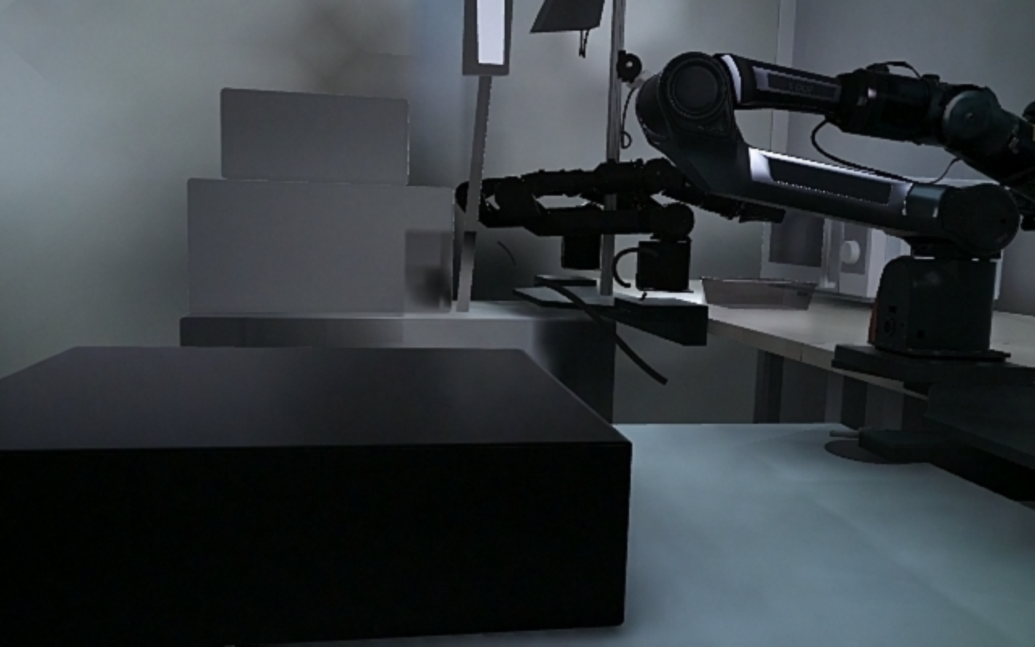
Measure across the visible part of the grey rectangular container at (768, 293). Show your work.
Physical span ≈ 19.9 cm
Edges: (703, 292), (811, 295)
Span in the image = √((811 − 703)² + (295 − 292)²) = 108 px
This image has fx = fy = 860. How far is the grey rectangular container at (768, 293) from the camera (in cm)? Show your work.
Depth = focal length × physical span ÷ span in the image = 860 × 19.9 ÷ 108 = 158.5 cm
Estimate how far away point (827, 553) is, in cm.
39.3
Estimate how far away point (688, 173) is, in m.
0.778
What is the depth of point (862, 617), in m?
0.329
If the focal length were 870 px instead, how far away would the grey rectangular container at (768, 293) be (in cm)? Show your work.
Depth = focal length × physical span ÷ span in the image = 870 × 19.9 ÷ 108 = 160.3 cm
